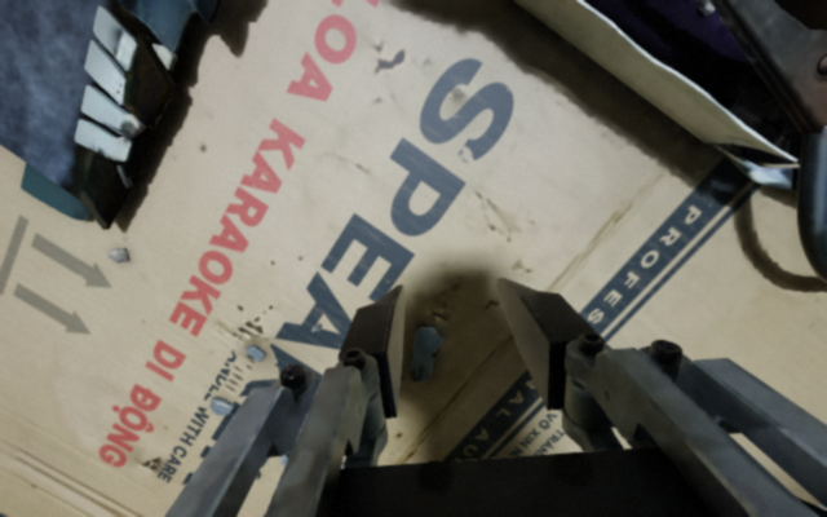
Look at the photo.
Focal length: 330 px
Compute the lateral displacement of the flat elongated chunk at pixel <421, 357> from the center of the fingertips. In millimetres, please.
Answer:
left 12
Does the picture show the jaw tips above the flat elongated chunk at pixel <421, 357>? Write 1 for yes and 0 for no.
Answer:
1
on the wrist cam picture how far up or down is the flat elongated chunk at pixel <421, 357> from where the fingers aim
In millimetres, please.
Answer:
down 79
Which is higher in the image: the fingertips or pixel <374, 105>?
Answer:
pixel <374, 105>
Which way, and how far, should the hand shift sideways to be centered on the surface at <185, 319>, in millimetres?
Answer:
left 181
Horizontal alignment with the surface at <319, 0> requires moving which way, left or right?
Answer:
left
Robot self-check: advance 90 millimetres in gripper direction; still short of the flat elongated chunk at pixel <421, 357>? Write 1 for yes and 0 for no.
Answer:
0
